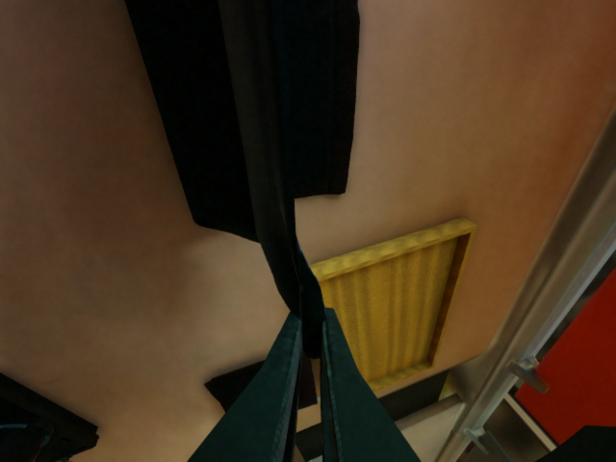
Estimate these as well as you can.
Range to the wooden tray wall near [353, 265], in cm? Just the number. 29.9
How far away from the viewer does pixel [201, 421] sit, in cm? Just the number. 43.3
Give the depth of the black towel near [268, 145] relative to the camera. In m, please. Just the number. 0.074
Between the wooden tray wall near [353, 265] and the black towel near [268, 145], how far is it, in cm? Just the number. 24.6
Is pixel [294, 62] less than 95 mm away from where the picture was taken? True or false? false
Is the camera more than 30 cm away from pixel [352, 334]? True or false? true
